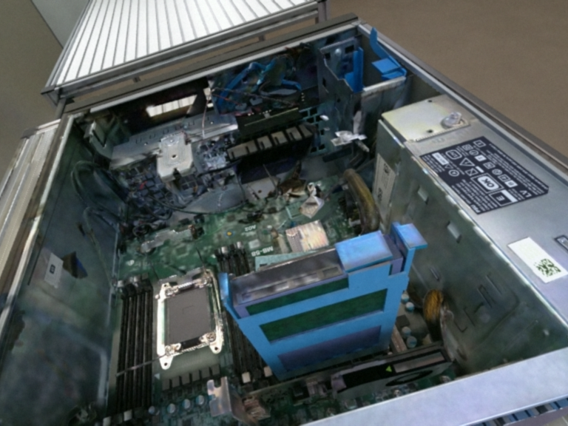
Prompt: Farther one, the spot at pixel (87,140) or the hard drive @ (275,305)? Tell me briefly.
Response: The spot at pixel (87,140), I'd say.

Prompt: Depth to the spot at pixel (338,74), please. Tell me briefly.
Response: The spot at pixel (338,74) sits about 448 millimeters away.

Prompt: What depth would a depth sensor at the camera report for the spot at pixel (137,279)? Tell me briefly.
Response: Around 377 millimeters.

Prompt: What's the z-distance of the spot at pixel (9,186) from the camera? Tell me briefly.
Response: Around 617 millimeters.

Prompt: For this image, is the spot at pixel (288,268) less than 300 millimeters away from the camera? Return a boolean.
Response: true

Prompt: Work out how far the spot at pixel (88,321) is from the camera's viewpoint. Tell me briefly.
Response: 323 millimeters, roughly.

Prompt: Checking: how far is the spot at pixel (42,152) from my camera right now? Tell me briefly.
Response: It's roughly 683 millimeters from the lens.

